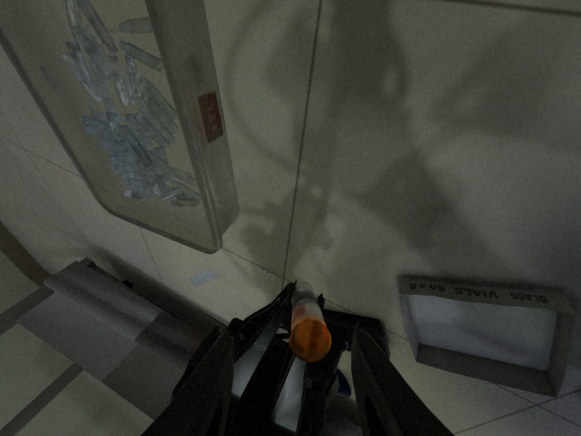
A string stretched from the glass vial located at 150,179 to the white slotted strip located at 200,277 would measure 31.5 cm.
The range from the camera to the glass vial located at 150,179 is 41.5 cm.
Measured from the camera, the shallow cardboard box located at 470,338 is 34.5 cm away.
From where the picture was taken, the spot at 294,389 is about 15.0 cm away.
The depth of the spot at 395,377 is 7.0 cm.
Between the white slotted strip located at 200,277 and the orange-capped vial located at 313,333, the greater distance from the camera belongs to the white slotted strip.
